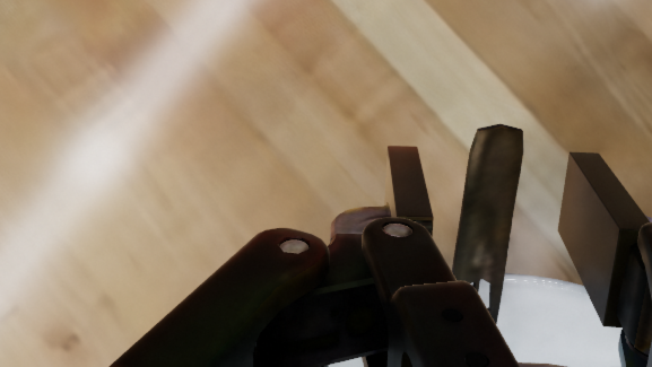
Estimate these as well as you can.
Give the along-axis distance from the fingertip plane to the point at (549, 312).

approx. 7 millimeters

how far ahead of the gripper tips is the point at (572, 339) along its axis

approx. 12 millimeters

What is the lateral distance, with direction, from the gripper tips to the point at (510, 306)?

right: 10 millimeters

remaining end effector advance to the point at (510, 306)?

approx. 8 millimeters

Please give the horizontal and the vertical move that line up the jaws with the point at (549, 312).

right: 20 millimeters; down: 40 millimeters

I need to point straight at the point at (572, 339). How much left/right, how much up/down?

right: 29 millimeters; down: 52 millimeters

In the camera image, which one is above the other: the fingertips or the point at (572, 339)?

the fingertips

